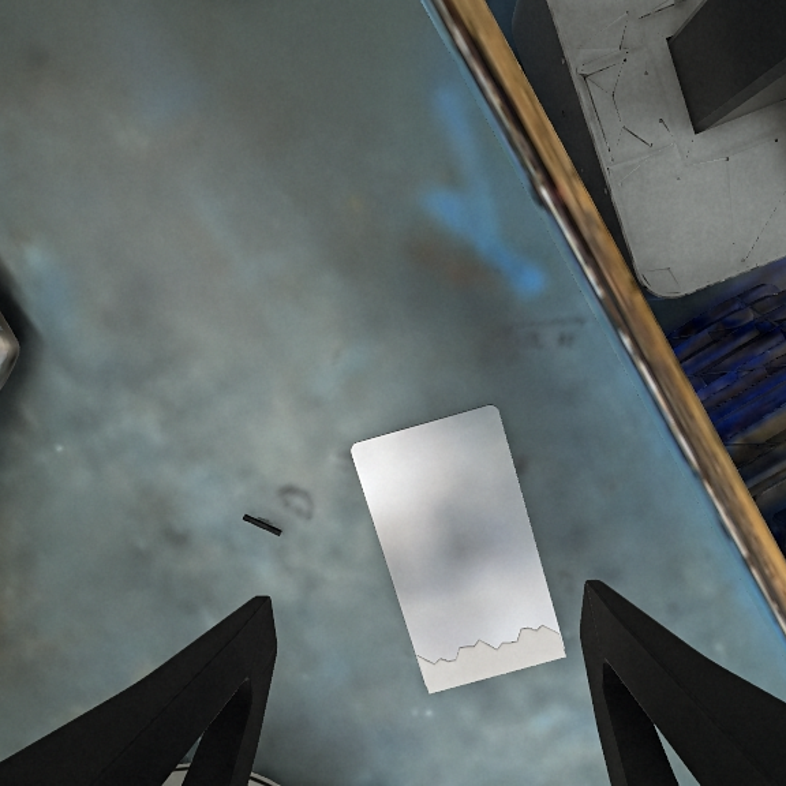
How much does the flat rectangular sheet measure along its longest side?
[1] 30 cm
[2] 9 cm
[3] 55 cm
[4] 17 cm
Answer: 2
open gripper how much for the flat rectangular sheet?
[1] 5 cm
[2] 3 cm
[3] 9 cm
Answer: 1
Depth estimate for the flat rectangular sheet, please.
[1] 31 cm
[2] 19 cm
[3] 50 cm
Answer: 2
